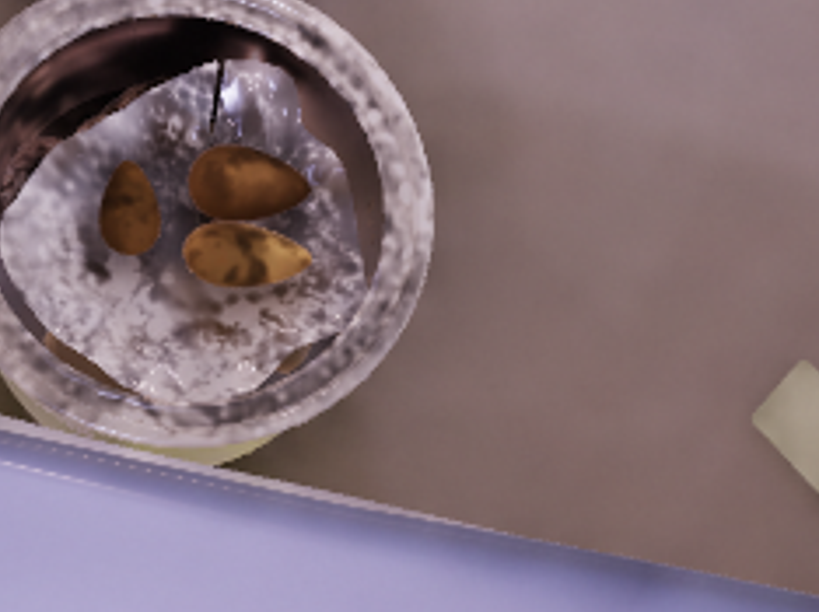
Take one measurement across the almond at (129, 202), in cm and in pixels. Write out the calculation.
Actual size ~ 1.7 cm
Edges: (129, 161), (129, 254)
Size in the image = 254 - 161 = 93 px
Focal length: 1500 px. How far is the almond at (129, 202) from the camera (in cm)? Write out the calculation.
Depth = focal length * actual size / size in the image = 1500 * 1.7 / 93 = 27.4 cm
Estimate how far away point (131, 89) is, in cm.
28.4
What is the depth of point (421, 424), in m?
0.309
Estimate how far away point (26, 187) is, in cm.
26.1
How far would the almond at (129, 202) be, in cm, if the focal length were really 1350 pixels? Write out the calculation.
Depth = focal length * actual size / size in the image = 1350 * 1.7 / 93 = 24.7 cm
